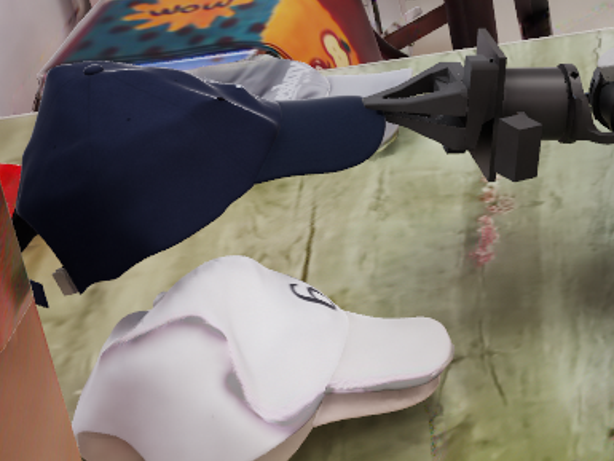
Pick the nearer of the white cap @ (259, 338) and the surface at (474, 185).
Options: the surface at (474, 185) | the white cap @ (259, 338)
the white cap @ (259, 338)
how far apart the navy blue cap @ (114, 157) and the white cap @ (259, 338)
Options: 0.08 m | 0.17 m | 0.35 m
0.17 m
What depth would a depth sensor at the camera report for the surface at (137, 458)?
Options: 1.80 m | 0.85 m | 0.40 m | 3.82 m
1.80 m
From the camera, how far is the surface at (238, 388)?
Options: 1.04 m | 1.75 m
1.75 m
